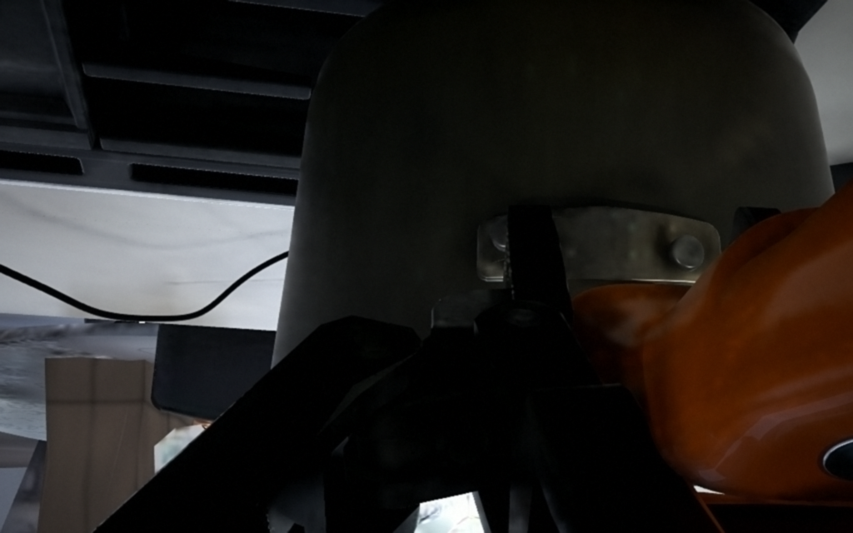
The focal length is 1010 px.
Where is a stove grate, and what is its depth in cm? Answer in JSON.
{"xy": [107, 27], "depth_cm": 38.6}
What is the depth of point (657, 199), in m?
0.220
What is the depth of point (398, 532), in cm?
12.6
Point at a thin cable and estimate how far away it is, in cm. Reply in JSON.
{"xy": [82, 306], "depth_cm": 49.4}
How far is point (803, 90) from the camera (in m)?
0.263
